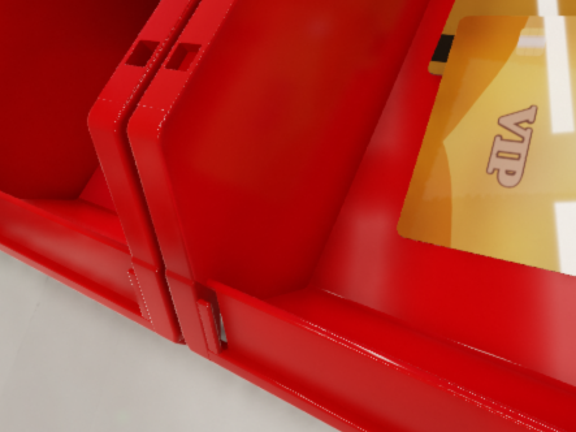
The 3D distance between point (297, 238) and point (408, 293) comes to 3.6 centimeters.
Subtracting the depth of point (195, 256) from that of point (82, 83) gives 9.8 centimeters.
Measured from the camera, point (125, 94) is 10.0 centimeters away.
